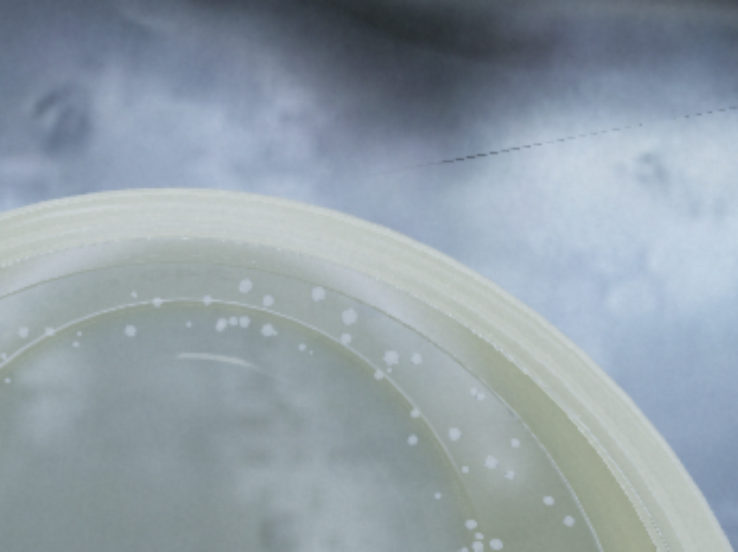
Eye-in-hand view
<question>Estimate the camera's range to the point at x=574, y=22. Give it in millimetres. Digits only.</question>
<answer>344</answer>
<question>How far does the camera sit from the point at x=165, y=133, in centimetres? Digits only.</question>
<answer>32.3</answer>
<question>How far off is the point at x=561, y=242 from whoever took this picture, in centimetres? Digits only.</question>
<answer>33.8</answer>
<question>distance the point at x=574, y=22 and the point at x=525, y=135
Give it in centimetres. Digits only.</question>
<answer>3.3</answer>
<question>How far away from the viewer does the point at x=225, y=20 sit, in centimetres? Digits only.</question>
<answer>32.9</answer>
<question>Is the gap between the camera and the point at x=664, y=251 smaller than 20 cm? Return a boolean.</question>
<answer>false</answer>
